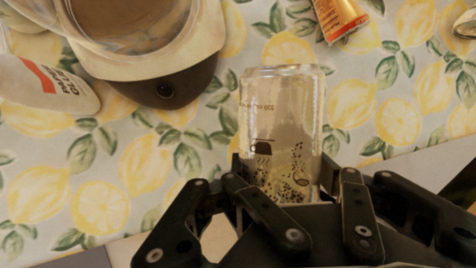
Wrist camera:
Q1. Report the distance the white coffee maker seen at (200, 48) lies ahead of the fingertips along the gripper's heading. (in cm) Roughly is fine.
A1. 9 cm

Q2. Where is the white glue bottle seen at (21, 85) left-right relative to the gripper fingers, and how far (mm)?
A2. Left 215 mm

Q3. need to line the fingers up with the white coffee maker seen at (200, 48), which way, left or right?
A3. Left

